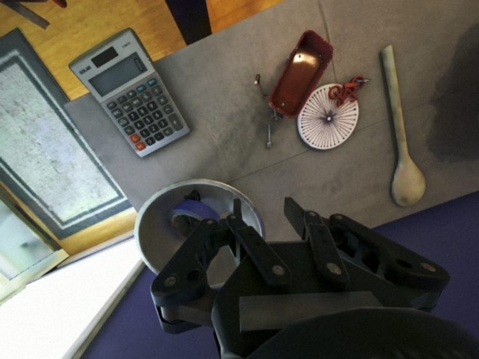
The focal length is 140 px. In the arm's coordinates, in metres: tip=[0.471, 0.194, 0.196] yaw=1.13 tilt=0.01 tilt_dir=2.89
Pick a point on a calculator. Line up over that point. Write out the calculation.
Calculator: pixel (140, 90)
Where the gripper would land: (250, 178)
Error right in the image ~ -0.168 m
Error up in the image ~ 0.145 m
Image right, in the arm's axes = (cos(yaw), sin(yaw)) = (cos(1.13), sin(1.13)) = (0.427, 0.904)
Image up, in the arm's axes = (-sin(yaw), cos(yaw)) = (-0.904, 0.427)
Move = error right * image right + error up * image up = -0.168 * (0.427, 0.904) + 0.145 * (-0.904, 0.427) = (-0.203, -0.090) m
New position = tip + move = (0.471, 0.194) + (-0.203, -0.090) = (0.268, 0.104) m
Distance to move = sqrt((-0.203)**2 + (-0.090)**2) = 0.222 m
Already lined up (within 0.02 m)? 0.222 >= 0.02, so no
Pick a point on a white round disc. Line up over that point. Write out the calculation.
White round disc: pixel (327, 133)
Where the gripper would land: (250, 178)
Error right in the image ~ 0.135 m
Error up in the image ~ 0.081 m
Image right, in the arm's axes = (cos(yaw), sin(yaw)) = (cos(1.13), sin(1.13)) = (0.427, 0.904)
Image up, in the arm's axes = (-sin(yaw), cos(yaw)) = (-0.904, 0.427)
Move = error right * image right + error up * image up = 0.135 * (0.427, 0.904) + 0.081 * (-0.904, 0.427) = (-0.016, 0.157) m
New position = tip + move = (0.471, 0.194) + (-0.016, 0.157) = (0.455, 0.351) m
Distance to move = sqrt((-0.016)**2 + 0.157**2) = 0.158 m
Already lined up (within 0.02 m)? 0.158 >= 0.02, so no
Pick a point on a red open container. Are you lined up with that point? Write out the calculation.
Red open container: pixel (298, 81)
Where the gripper would land: (250, 178)
Error right in the image ~ 0.067 m
Error up in the image ~ 0.155 m
Image right, in the arm's axes = (cos(yaw), sin(yaw)) = (cos(1.13), sin(1.13)) = (0.427, 0.904)
Image up, in the arm's axes = (-sin(yaw), cos(yaw)) = (-0.904, 0.427)
Move = error right * image right + error up * image up = 0.067 * (0.427, 0.904) + 0.155 * (-0.904, 0.427) = (-0.112, 0.127) m
New position = tip + move = (0.471, 0.194) + (-0.112, 0.127) = (0.359, 0.321) m
Distance to move = sqrt((-0.112)**2 + 0.127**2) = 0.169 m
Lined up (within 0.02 m)? 0.169 >= 0.02, so no
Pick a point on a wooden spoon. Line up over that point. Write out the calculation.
Wooden spoon: pixel (410, 187)
Where the gripper would land: (250, 178)
Error right in the image ~ 0.327 m
Error up in the image ~ -0.024 m
Image right, in the arm's axes = (cos(yaw), sin(yaw)) = (cos(1.13), sin(1.13)) = (0.427, 0.904)
Image up, in the arm's axes = (-sin(yaw), cos(yaw)) = (-0.904, 0.427)
Move = error right * image right + error up * image up = 0.327 * (0.427, 0.904) + (-0.024) * (-0.904, 0.427) = (0.161, 0.285) m
New position = tip + move = (0.471, 0.194) + (0.161, 0.285) = (0.632, 0.479) m
Distance to move = sqrt(0.161**2 + 0.285**2) = 0.327 m
Already lined up (within 0.02 m)? 0.327 >= 0.02, so no
